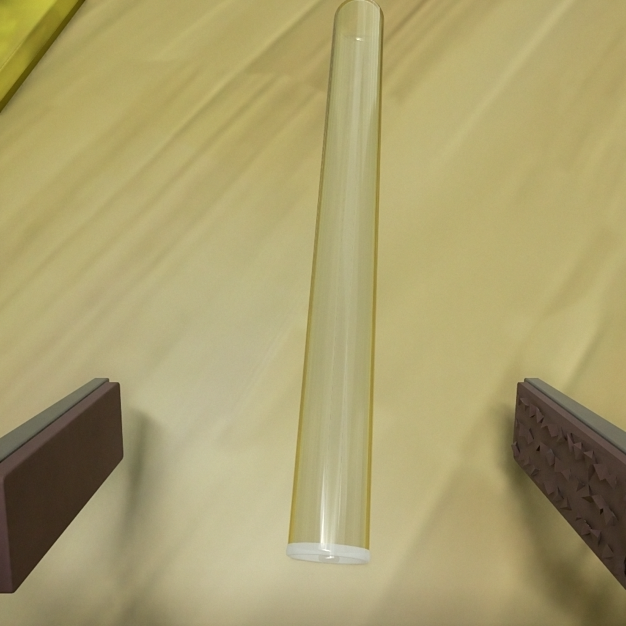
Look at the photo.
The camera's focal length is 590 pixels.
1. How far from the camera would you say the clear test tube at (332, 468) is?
13.9 cm
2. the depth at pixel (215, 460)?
16.1 cm
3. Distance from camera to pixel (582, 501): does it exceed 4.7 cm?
Yep
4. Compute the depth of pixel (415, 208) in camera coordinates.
19.7 cm
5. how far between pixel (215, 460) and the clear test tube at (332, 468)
3.8 cm
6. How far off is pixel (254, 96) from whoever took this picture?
22.5 cm
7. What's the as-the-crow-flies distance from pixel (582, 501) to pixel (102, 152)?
19.1 cm
